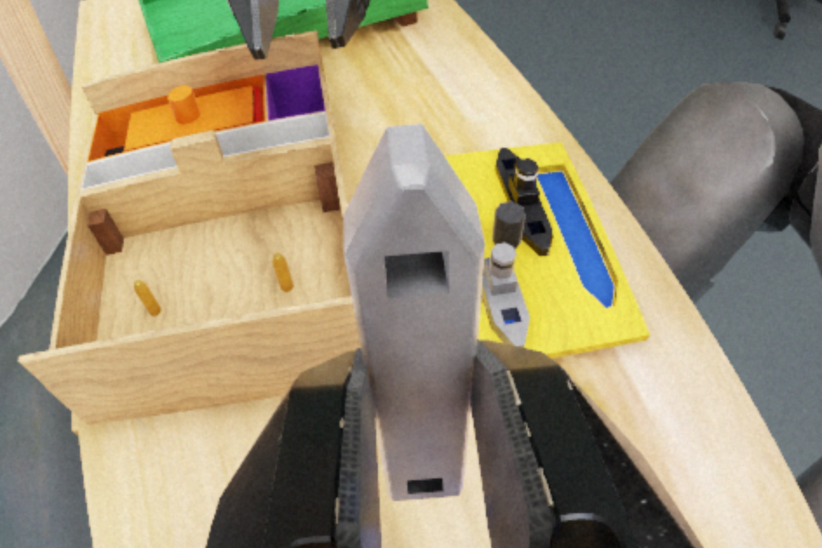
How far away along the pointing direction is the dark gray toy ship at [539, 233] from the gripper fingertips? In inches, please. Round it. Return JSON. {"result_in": 7}
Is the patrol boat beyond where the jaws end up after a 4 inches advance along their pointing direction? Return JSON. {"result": true}
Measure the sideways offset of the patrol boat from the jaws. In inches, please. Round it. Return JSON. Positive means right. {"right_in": 2}
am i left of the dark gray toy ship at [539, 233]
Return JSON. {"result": true}
